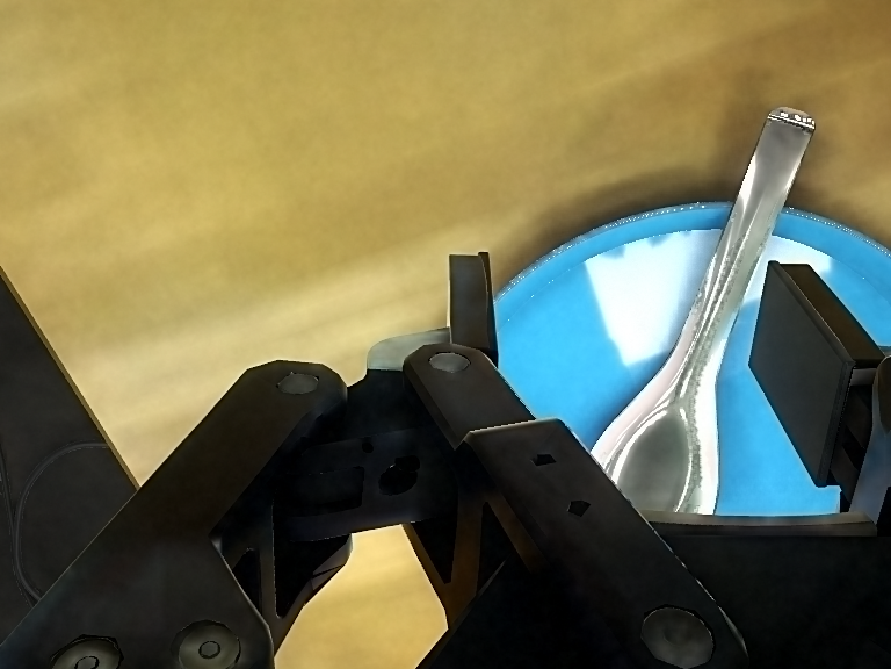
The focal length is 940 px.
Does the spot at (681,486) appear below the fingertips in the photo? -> Yes
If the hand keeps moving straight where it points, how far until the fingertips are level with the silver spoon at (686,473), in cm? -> 10.0 centimetres
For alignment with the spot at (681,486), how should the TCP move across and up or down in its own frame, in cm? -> Right: 4.7 centimetres; down: 11.4 centimetres
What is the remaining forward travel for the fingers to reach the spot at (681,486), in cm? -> 9.8 centimetres
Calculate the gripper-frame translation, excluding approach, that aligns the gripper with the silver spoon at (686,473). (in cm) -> Right: 4.8 centimetres; down: 11.0 centimetres
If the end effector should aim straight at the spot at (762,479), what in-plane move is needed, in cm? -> Right: 7.8 centimetres; down: 12.0 centimetres
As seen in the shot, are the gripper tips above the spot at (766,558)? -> Yes
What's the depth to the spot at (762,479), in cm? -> 32.3 centimetres
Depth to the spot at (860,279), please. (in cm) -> 28.9 centimetres
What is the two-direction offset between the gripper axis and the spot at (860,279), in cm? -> Right: 9.7 centimetres; down: 4.5 centimetres
